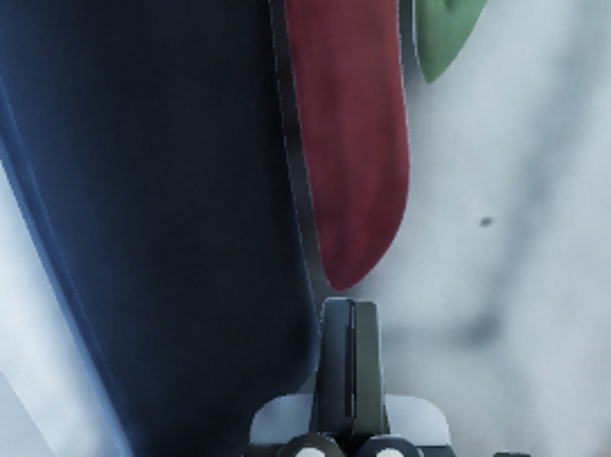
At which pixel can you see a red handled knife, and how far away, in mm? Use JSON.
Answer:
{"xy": [330, 66], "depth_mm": 91}

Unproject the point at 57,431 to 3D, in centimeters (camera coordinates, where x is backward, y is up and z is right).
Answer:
(-8.9, -2.9, -3.4)

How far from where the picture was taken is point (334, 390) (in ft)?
0.372

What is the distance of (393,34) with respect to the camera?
88 millimetres

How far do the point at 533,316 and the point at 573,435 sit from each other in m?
0.026

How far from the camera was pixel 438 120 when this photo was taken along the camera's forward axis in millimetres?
112

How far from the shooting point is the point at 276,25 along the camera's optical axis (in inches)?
3.84

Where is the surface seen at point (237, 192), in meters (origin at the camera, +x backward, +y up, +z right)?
(-0.100, 0.005, -0.010)

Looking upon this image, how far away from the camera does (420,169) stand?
11.9 centimetres

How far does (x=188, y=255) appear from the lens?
0.097m

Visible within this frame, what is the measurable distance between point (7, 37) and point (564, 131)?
90mm

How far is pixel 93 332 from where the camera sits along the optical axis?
0.284 ft

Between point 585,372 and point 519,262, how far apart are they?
0.098 ft

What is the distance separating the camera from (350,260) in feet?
0.379

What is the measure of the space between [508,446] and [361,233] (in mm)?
66
